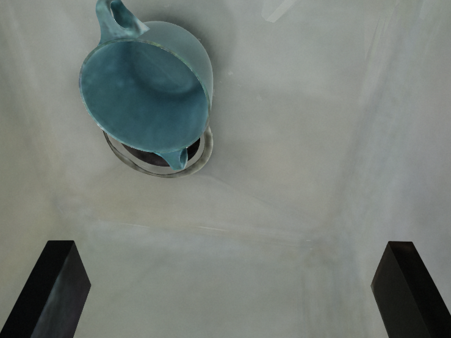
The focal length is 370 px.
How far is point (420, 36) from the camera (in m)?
0.254
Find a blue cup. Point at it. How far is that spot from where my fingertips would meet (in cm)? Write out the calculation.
Where the fingertips would meet: at (231, 227), depth ≈ 11.6 cm
Blue cup: at (173, 76), depth ≈ 32.2 cm
Forward = object depth − fingertip depth = 32.2 − 11.6 = 20.6 cm
Right of the fingertips ≈ -5.1 cm
Down from the fingertips ≈ -8.6 cm
Total distance = √(forward² + right² + down²) = √(20.6² + (-5.1)² + (-8.6)²) = 22.9 cm
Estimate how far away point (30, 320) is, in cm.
8.1
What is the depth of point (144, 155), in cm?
41.3
